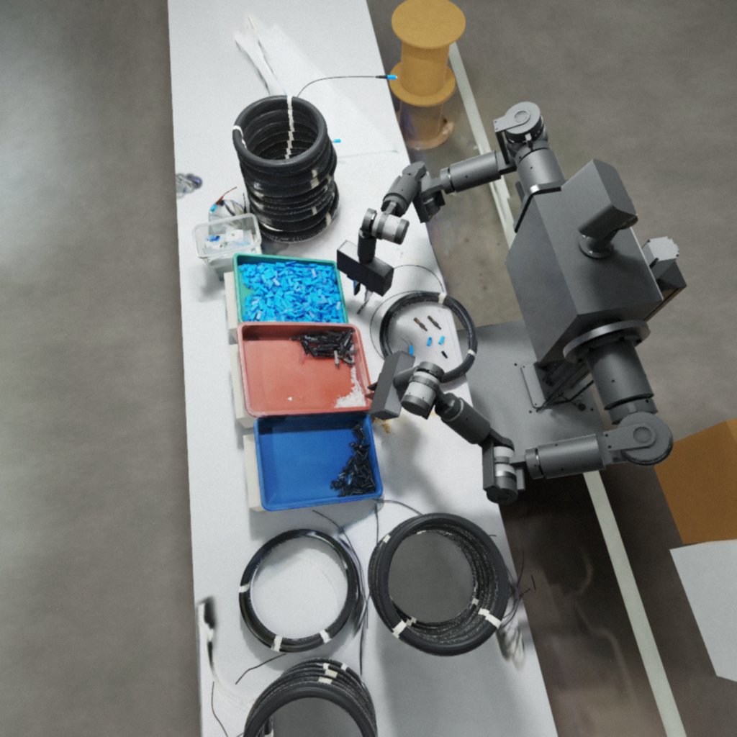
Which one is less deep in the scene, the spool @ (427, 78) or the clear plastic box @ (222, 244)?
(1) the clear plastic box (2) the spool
1
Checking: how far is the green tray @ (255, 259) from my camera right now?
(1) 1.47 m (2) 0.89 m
1
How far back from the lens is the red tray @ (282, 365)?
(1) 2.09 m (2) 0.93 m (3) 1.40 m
3
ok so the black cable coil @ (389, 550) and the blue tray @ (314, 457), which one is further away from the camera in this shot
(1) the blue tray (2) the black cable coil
1
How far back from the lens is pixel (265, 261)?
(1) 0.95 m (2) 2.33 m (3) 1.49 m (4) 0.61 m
3
